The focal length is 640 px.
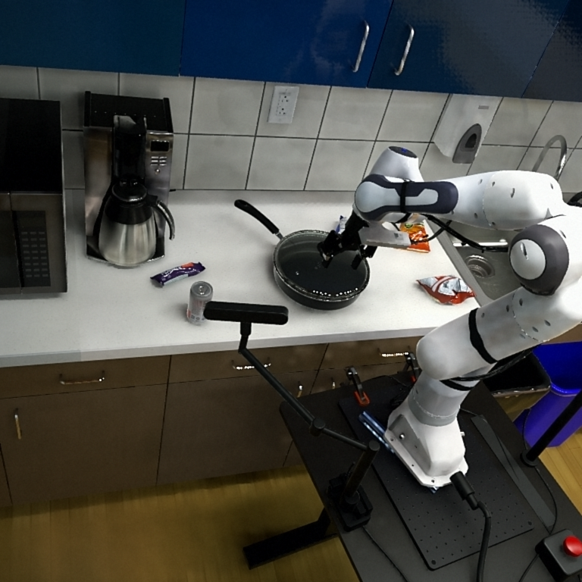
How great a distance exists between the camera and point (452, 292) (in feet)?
6.052

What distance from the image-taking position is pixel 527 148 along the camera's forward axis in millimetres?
2273

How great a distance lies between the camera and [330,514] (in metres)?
1.419

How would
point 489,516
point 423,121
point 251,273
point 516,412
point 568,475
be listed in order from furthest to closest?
point 568,475, point 516,412, point 423,121, point 251,273, point 489,516

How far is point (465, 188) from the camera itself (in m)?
1.191

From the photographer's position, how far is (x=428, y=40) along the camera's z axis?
143.7 centimetres

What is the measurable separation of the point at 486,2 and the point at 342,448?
1073 millimetres

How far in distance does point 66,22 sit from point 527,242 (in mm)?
935

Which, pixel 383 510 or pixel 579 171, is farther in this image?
pixel 579 171

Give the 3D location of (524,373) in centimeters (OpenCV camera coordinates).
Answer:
(86.0, 30.5, 234.6)

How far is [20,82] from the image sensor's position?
1.637 metres

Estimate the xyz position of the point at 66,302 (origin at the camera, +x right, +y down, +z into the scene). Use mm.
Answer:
(-559, 29, 1587)

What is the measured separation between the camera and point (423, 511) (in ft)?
4.778

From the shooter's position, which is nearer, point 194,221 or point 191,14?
point 191,14

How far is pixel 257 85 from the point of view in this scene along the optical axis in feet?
5.956

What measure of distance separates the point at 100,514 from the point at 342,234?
1.281 meters

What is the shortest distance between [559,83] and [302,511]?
5.206 feet
